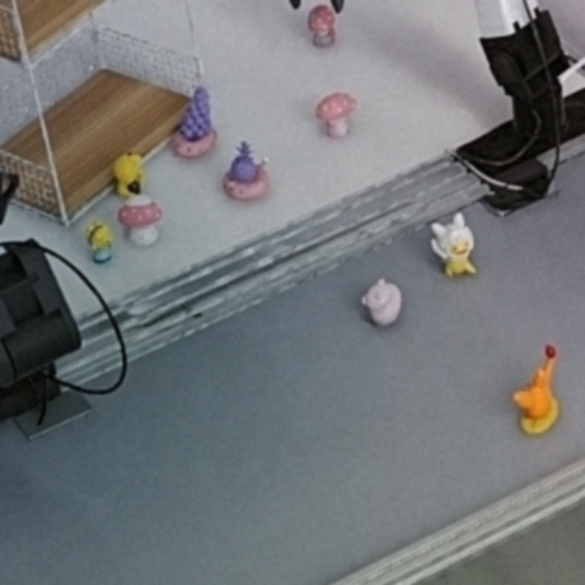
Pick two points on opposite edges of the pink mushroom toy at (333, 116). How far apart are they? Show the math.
True size ≈ 6.2 cm
Opposite edges: (329, 137), (339, 92)
Apparent size = √((339 − 329)² + (137 − 92)²) = 46 px
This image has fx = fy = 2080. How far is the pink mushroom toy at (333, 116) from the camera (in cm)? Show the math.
Distance = focal length × true size ÷ apparent size = 2080 × 6.2 ÷ 46 = 280.3 cm
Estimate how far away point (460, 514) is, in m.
2.162
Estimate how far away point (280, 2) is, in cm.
299.2
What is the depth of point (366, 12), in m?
2.931
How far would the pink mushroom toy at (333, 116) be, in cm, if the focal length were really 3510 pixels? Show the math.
Distance = focal length × true size ÷ apparent size = 3510 × 6.2 ÷ 46 = 473.1 cm
